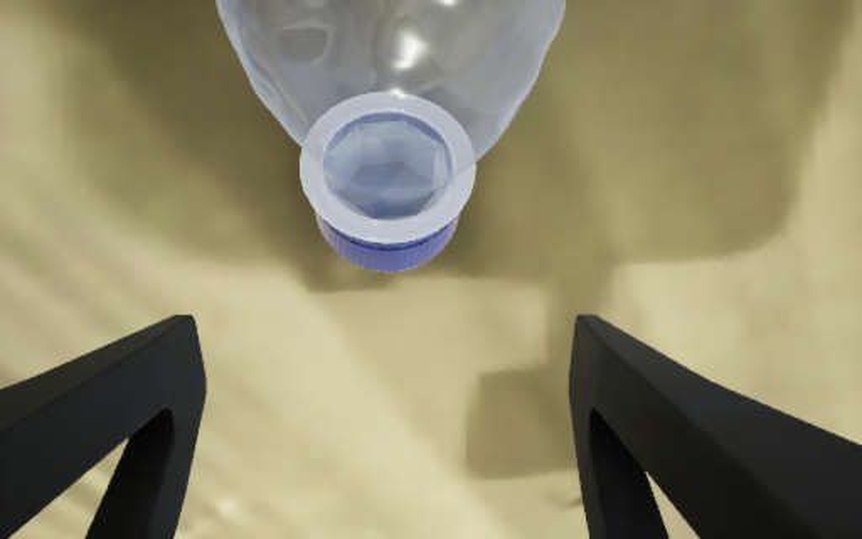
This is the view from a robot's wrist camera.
| gripper advance needed to reach the point at (696, 177) | 3 inches. |
| the point at (457, 464) relative to gripper | 1 inch right, 4 inches down, 3 inches forward. |
| gripper lateral delta to the point at (837, 341) | 5 inches right. |
| the point at (696, 177) side-to-side offset from the jaws | 3 inches right. |
